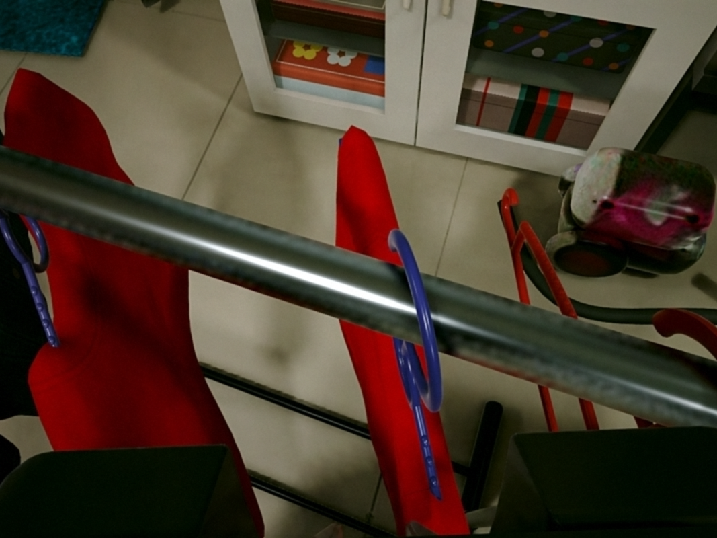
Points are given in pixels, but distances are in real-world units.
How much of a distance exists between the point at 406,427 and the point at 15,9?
1.760m

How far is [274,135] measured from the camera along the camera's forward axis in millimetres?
1378

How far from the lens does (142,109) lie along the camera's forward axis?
4.677ft

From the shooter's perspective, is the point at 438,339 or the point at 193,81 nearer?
the point at 438,339

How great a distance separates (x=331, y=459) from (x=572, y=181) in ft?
2.362

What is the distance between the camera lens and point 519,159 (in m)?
1.253

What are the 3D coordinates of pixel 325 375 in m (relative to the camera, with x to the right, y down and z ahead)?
(-0.065, 0.209, 1.144)

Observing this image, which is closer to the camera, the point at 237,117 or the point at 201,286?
the point at 201,286

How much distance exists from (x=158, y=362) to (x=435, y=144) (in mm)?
996

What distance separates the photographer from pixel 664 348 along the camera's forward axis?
17.6cm

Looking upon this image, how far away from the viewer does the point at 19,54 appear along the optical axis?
1.517 m

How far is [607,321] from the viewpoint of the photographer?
1.163 meters

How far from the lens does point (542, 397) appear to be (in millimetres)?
338

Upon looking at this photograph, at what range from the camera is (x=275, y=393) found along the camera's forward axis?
44.60 inches

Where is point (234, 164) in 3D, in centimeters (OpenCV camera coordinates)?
(-29.0, -24.4, 135.0)

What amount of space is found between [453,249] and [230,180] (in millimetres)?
530

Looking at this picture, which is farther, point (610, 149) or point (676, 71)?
point (610, 149)
